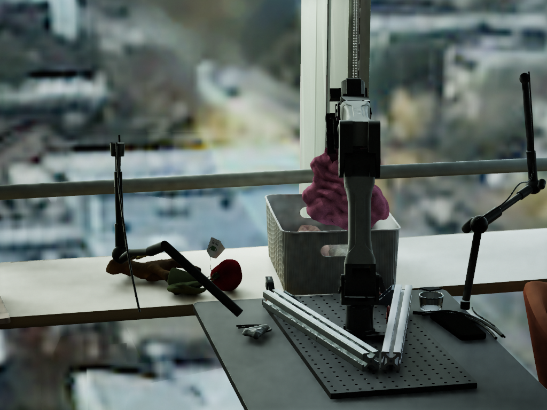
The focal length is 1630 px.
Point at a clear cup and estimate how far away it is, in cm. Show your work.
Location: (429, 297)
Edges: (419, 301), (442, 301)
Span in the image = 442 - 419 = 23 px
Real span ≈ 5.3 cm
Distance = focal length · real span / span in the image = 1630 · 5.3 / 23 = 375.6 cm
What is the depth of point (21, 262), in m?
4.150
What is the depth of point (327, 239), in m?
3.869
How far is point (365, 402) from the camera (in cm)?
319.9
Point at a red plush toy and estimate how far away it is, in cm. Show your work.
Location: (223, 279)
Edges: (210, 275), (242, 275)
Span in the image = 242 - 210 = 32 px
Real span ≈ 7.7 cm
Distance = focal length · real span / span in the image = 1630 · 7.7 / 32 = 392.2 cm
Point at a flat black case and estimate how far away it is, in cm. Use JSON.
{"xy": [471, 333], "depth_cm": 355.8}
